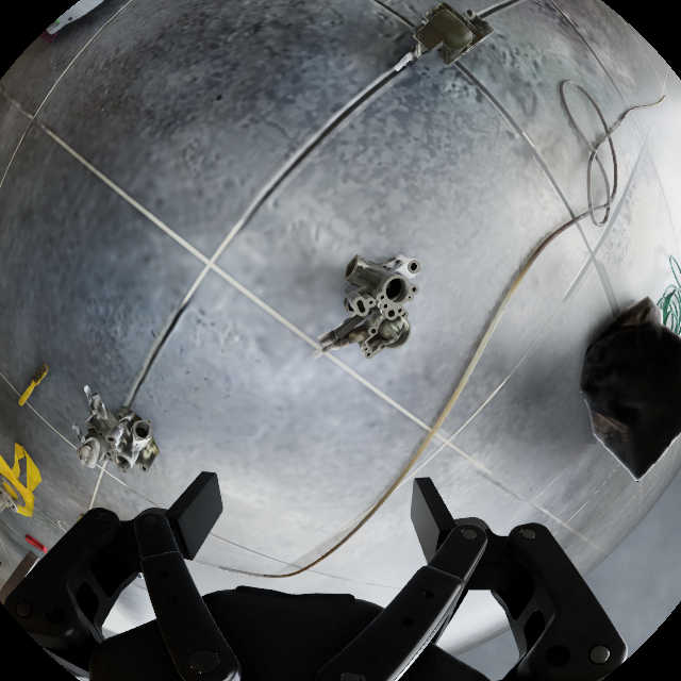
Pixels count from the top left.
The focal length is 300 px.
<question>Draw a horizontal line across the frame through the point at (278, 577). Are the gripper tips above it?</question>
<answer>yes</answer>
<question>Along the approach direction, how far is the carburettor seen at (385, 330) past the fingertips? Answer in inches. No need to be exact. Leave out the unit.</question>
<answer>8</answer>
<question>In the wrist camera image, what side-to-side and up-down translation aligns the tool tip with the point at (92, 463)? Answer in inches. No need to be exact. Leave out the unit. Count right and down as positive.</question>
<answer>-12, 4</answer>
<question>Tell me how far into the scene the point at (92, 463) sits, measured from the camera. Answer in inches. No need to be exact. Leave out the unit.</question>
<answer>10</answer>
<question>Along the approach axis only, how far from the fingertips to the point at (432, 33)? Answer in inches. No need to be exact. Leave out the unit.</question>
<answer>3</answer>
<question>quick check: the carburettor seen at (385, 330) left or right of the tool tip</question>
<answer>right</answer>
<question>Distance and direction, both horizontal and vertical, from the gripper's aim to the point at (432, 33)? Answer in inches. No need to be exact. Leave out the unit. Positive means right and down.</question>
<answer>4, -15</answer>
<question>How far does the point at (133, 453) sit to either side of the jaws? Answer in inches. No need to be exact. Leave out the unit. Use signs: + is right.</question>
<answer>-10</answer>
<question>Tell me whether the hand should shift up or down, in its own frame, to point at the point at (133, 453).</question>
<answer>down</answer>
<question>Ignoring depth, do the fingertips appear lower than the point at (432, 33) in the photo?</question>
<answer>yes</answer>
